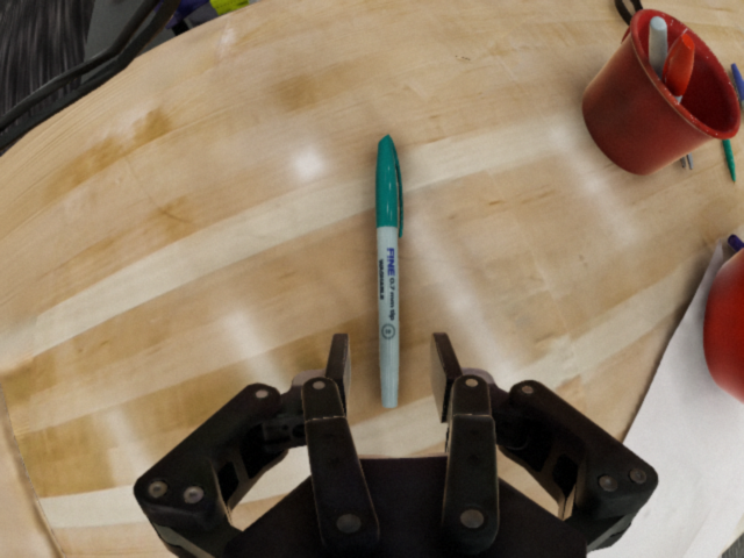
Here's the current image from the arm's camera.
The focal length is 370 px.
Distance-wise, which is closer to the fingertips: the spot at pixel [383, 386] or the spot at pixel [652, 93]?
It's the spot at pixel [383, 386] that's closer.
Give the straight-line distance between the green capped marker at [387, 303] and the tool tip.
approx 27 millimetres
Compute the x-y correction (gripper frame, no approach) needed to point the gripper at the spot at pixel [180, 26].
You'd move 184 millimetres to the left and 221 millimetres up.
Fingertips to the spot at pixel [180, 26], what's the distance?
Distance is 336 millimetres.
